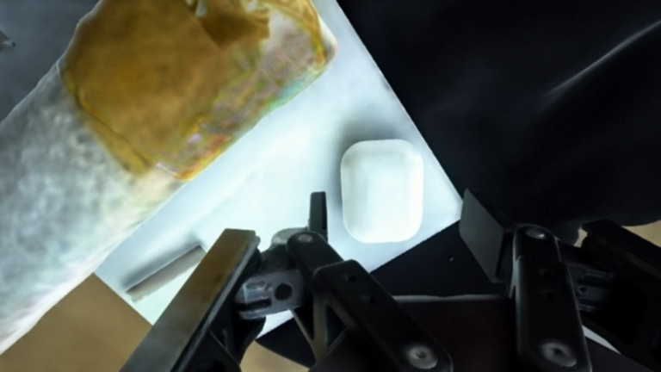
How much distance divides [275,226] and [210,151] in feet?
0.280

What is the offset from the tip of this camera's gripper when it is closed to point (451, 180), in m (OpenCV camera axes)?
(0.042, -0.012, 0.052)

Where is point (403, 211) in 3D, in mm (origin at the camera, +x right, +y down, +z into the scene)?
(36, 12, 195)

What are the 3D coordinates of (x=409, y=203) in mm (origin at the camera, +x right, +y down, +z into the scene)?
(38, 9, 193)

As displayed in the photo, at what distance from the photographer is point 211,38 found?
130 mm

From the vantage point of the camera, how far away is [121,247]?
0.229 meters

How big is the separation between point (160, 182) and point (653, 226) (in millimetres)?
295

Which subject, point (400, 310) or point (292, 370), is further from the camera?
point (292, 370)

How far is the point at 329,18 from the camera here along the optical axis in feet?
0.599

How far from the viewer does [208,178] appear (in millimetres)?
213

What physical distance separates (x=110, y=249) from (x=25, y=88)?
96 millimetres

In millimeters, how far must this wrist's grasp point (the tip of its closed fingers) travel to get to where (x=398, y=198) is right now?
19

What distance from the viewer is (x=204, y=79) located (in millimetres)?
134

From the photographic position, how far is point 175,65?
13.4cm

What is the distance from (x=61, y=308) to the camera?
267 mm

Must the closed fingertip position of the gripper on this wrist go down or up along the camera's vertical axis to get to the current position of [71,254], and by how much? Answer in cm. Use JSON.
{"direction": "down", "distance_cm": 1.8}

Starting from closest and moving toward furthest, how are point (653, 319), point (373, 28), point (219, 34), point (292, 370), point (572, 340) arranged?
1. point (572, 340)
2. point (653, 319)
3. point (219, 34)
4. point (373, 28)
5. point (292, 370)

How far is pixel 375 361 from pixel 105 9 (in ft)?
0.434

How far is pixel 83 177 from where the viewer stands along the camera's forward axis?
0.146 meters

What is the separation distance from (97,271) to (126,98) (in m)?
0.144

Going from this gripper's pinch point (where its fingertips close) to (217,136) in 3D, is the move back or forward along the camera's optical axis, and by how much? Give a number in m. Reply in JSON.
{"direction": "back", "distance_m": 0.029}

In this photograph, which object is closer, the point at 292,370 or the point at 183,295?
the point at 183,295

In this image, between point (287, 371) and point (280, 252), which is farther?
point (287, 371)

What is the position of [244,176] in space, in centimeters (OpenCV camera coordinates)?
(-4.6, -0.5, 21.2)

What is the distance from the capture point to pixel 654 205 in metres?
0.189

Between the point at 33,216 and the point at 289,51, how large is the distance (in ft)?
0.375

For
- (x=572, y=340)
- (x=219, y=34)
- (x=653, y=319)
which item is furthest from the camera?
(x=219, y=34)
